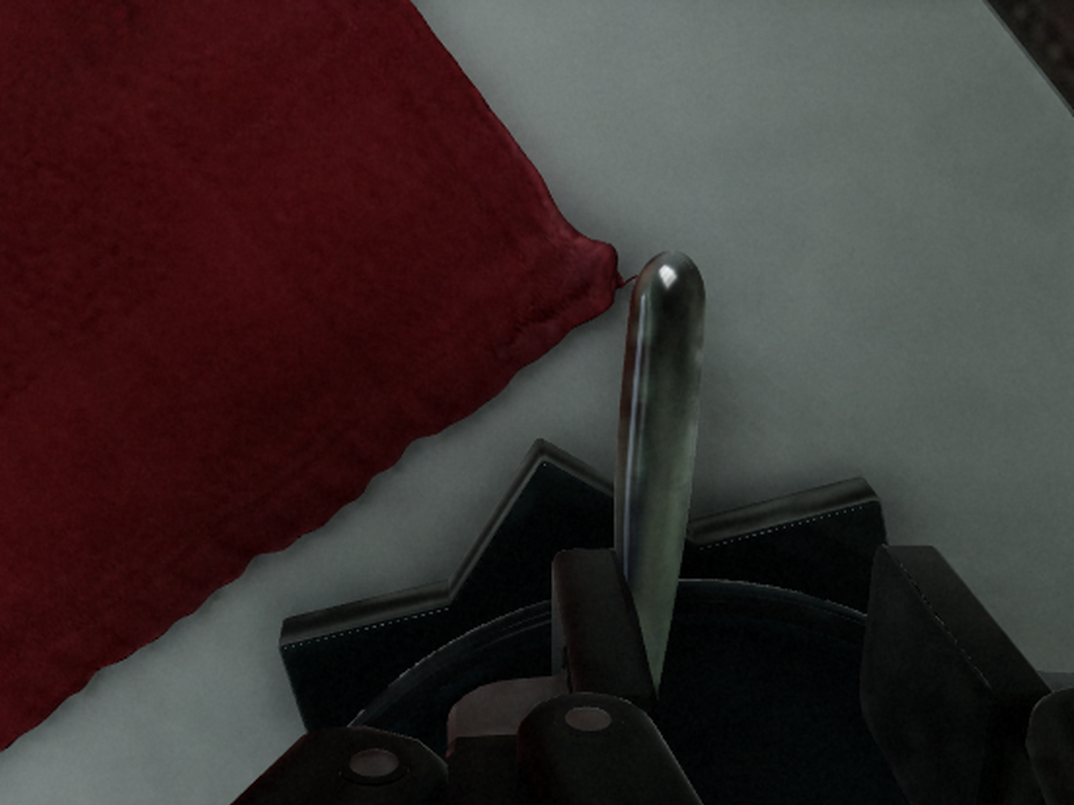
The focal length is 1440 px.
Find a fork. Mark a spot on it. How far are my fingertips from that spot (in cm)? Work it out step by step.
Where the fingertips would meet: pixel (736, 623), depth ≈ 16.8 cm
Fork: pixel (642, 421), depth ≈ 18.8 cm
Ahead = object depth - fingertip depth = 18.8 - 16.8 = 2.0 cm
Right of the fingertips ≈ -0.8 cm
Down from the fingertips ≈ -2.4 cm
Straight-line distance = √(ahead² + right² + down²) = √(2.0² + (-0.8)² + (-2.4)²) = 3.2 cm
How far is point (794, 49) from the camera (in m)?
0.216
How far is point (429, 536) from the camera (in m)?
0.244
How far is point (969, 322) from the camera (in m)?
0.231
